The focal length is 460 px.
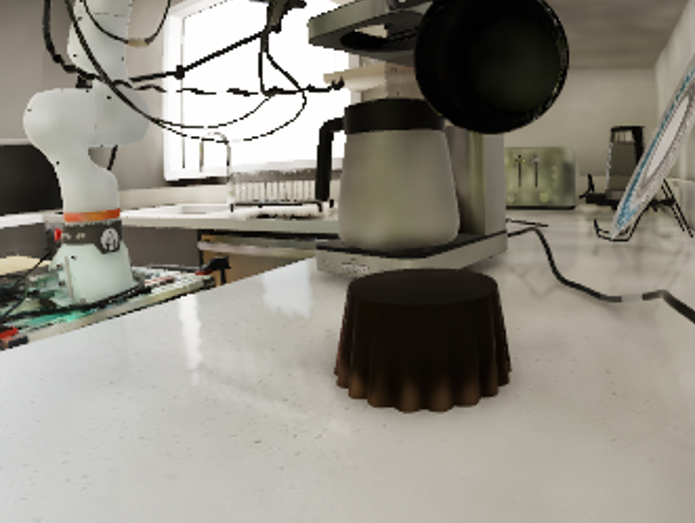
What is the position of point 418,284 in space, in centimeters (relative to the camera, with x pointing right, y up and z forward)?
(4.5, -1.5, 28.6)

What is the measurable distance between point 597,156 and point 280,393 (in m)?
1.574

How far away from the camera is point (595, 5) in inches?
30.89

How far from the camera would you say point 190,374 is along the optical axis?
0.300 metres

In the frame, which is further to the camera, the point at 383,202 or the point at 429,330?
the point at 383,202

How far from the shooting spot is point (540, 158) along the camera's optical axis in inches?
50.28

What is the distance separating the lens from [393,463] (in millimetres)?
198

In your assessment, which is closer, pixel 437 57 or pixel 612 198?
pixel 437 57

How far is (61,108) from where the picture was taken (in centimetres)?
65.2

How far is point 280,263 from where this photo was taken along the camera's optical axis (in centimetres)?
143.1

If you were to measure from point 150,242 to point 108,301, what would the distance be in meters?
1.120

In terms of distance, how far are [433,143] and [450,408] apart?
35.4cm

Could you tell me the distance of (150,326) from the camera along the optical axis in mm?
402

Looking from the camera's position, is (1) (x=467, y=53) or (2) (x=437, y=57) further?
(1) (x=467, y=53)

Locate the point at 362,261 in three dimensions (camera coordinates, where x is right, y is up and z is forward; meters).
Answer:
(0.017, 0.000, 0.531)

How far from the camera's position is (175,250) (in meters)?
1.695

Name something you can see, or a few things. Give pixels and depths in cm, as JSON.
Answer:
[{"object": "filter basket", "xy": [523, 55], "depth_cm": 41.5}, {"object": "coffee pot", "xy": [389, 183], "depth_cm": 50.9}, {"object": "dark brown fluted cylinder", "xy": [462, 332], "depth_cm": 24.3}, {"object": "blue patterned round plate", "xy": [679, 91], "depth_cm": 73.5}]

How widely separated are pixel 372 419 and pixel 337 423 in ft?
0.064
